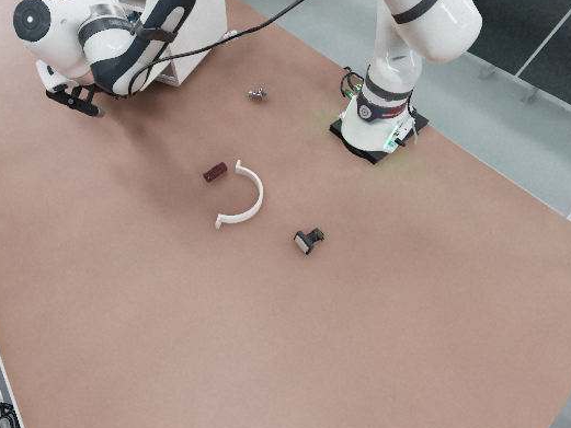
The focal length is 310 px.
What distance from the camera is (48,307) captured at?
23.60 inches

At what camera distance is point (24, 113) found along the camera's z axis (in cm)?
85.2

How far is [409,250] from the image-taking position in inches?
30.22

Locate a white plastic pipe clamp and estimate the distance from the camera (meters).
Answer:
(242, 217), 0.737 meters

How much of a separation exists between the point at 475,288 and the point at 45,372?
894 millimetres

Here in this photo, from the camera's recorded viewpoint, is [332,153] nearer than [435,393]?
No

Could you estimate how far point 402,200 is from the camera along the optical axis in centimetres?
83.8

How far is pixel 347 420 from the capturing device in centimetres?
57.9

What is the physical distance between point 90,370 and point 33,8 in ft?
2.095

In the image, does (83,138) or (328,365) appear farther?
(83,138)

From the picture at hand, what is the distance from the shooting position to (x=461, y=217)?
0.832 m

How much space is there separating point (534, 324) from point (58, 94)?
1.123 meters

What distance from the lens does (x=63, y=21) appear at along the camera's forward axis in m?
0.467

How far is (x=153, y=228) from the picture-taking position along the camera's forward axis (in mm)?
716

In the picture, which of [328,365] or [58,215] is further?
[58,215]

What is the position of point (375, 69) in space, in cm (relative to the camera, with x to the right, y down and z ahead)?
(19.7, -32.8, 71.9)

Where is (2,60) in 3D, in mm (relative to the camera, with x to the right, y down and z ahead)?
(-987, -536, 959)

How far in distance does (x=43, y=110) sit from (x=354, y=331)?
1.065m
